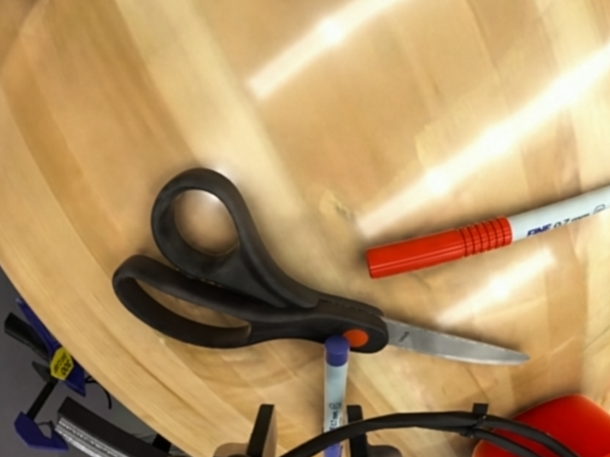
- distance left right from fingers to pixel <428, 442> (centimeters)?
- right by 7.8cm
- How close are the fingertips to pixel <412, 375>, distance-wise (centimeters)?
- 5.7cm
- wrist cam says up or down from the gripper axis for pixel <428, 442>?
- down
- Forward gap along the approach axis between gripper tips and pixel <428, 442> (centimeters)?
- 5.5cm
